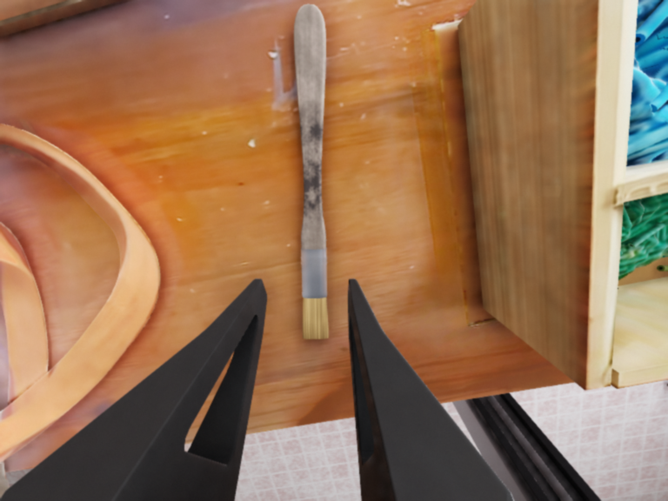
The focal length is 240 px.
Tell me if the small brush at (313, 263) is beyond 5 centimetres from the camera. yes
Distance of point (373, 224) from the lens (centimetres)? about 12.5 centimetres
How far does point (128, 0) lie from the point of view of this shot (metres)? about 0.102 metres
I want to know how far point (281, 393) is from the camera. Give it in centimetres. about 15.2 centimetres
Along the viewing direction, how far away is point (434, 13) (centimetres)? about 10.3 centimetres
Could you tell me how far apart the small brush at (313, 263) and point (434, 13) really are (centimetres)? about 12.3 centimetres
